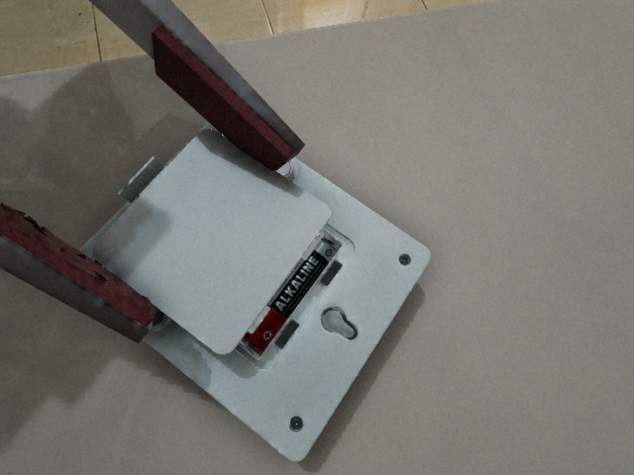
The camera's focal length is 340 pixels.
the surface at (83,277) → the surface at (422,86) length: 173 mm.
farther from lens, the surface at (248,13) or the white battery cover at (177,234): The surface at (248,13).
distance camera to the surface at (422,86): 177 mm.
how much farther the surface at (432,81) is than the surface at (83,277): 107 mm.
